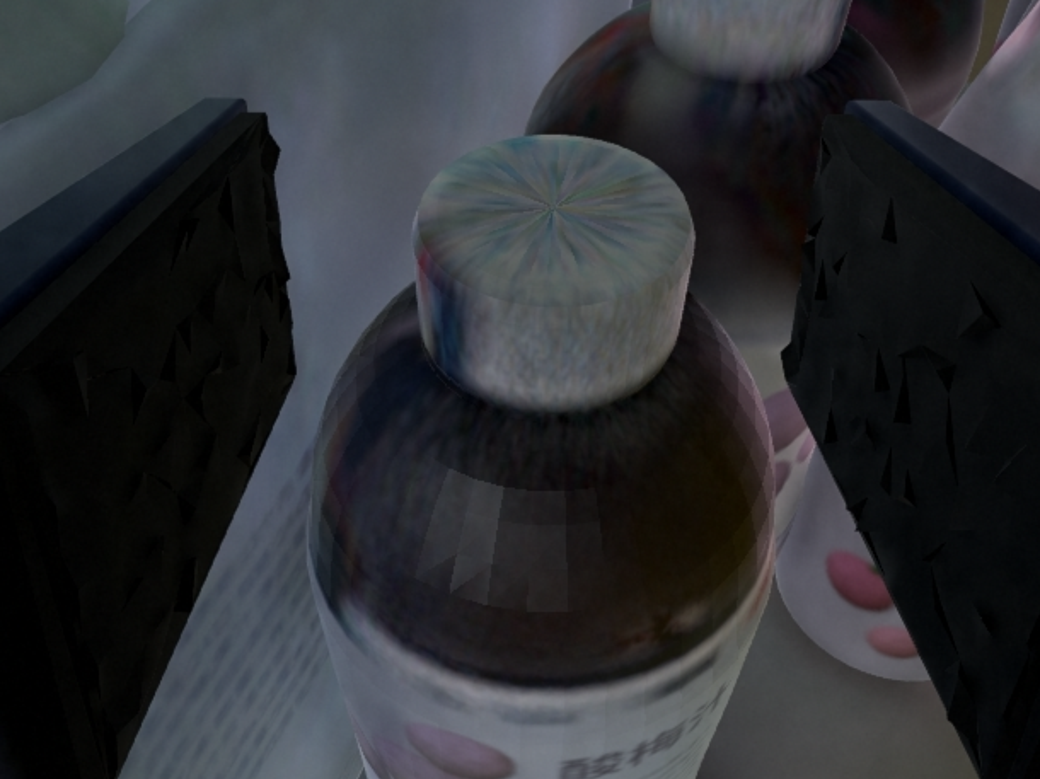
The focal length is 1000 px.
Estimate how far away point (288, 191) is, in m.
0.132
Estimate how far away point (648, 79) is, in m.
0.164
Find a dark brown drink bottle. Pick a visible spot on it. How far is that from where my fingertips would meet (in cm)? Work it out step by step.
Where the fingertips would meet: pixel (542, 252), depth ≈ 9.0 cm
Dark brown drink bottle: pixel (561, 571), depth ≈ 11.6 cm
Ahead = object depth - fingertip depth = 11.6 - 9.0 = 2.6 cm
Right of the fingertips ≈ 0.3 cm
Down from the fingertips ≈ 3.3 cm
Total distance = √(ahead² + right² + down²) = √(2.6² + 0.3² + 3.3²) = 4.2 cm
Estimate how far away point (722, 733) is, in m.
0.254
